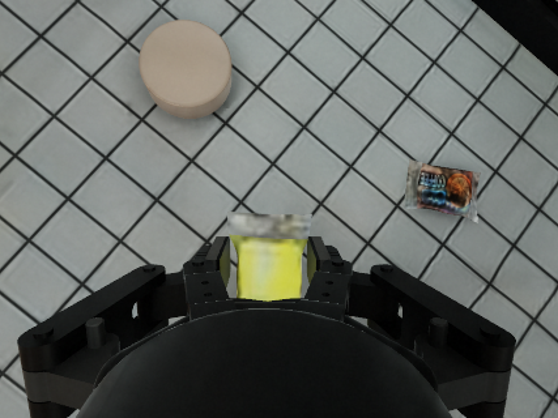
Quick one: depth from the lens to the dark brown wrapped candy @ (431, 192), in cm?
29.0 cm, roughly.
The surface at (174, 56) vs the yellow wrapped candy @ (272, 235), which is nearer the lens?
The yellow wrapped candy @ (272, 235) is closer to the camera.
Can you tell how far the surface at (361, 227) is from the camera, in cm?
It's 28.7 cm away.
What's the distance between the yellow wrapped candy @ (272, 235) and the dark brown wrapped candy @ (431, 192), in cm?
Around 15.8 cm, point to point.
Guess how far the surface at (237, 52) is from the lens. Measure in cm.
That's 28.7 cm.
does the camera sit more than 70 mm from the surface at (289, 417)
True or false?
False
